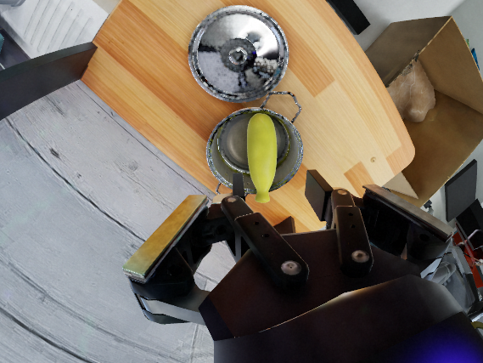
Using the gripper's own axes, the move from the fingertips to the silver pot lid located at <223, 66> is 3.7cm to the left, 8.5cm up and 8.2cm forward.
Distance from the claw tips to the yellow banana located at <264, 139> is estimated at 6.6cm.
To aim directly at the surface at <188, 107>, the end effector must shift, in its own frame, up.
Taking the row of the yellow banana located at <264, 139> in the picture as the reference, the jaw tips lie below it.
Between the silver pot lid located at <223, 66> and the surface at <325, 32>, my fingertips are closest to the silver pot lid located at <223, 66>.
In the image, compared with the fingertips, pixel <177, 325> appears lower.
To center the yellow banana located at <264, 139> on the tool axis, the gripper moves 0.1cm to the right and 1.4cm up.
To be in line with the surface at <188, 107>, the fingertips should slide 7.7cm to the left.
